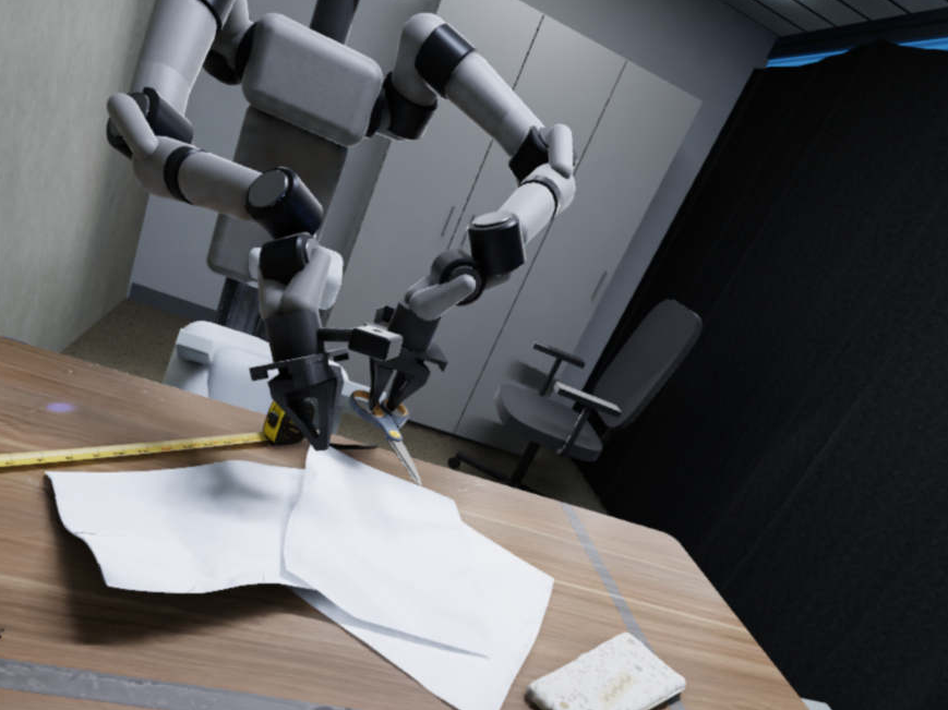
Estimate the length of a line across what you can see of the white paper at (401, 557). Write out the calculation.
Actual size: about 21.9 cm
Edge pixels: (293, 510), (478, 590)
Size in the image = sqrt((478 - 293)^2 + (590 - 510)^2) = 202 px
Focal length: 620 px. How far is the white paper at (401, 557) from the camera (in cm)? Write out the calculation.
Distance = focal length * actual size / size in the image = 620 * 21.9 / 202 = 67.2 cm
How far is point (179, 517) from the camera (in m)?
0.593
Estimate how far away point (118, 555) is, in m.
0.473
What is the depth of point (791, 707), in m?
0.733
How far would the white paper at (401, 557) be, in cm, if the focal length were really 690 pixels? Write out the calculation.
Distance = focal length * actual size / size in the image = 690 * 21.9 / 202 = 74.8 cm
